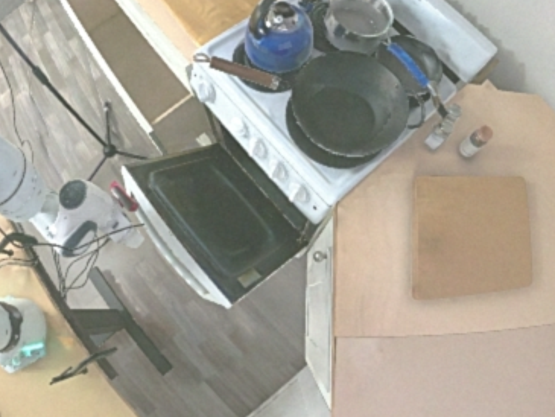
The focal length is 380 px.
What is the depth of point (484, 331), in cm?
75.9
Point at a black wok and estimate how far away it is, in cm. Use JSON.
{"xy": [332, 99], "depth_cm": 84.5}
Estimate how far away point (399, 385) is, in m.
0.70
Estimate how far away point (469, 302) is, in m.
0.78
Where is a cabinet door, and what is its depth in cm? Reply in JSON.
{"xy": [309, 299], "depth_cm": 142.4}
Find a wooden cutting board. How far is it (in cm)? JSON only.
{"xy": [459, 224], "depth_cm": 80.1}
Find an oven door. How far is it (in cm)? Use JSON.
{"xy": [256, 233], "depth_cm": 116.2}
